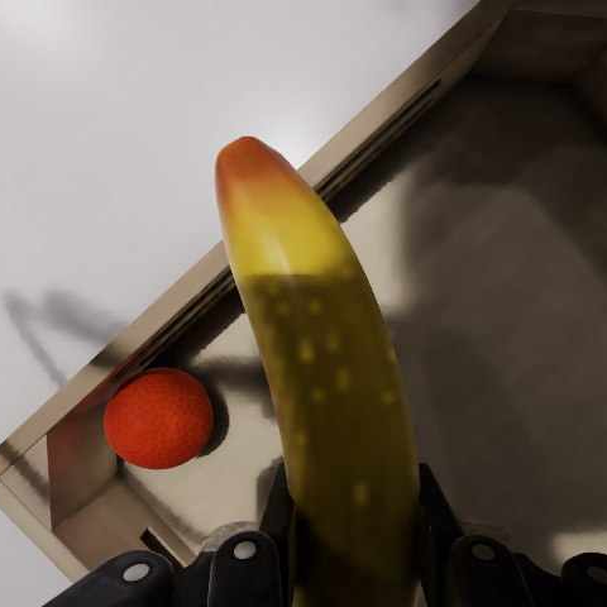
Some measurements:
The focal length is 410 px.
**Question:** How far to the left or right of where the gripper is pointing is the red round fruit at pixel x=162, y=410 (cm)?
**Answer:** Roughly 7.4 centimetres to the left for the red round fruit at pixel x=162, y=410.

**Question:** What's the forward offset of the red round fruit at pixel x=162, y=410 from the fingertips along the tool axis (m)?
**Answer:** 0.042 metres in the pointing direction.

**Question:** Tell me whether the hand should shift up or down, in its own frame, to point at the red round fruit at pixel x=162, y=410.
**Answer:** In the gripper's own frame, the vertical direction toward the red round fruit at pixel x=162, y=410 is up.

